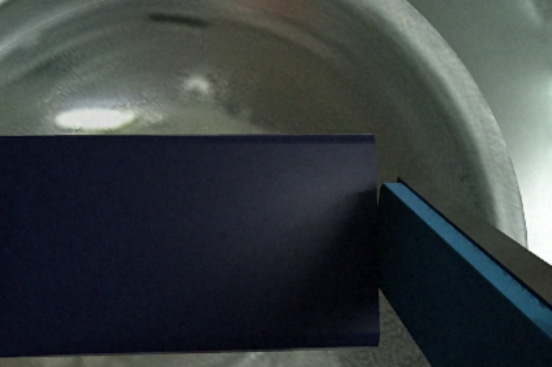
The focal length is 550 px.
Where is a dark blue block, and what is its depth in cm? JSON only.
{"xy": [54, 208], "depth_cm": 8.7}
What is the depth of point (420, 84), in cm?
16.6
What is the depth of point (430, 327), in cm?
6.9
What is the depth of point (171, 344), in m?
0.087
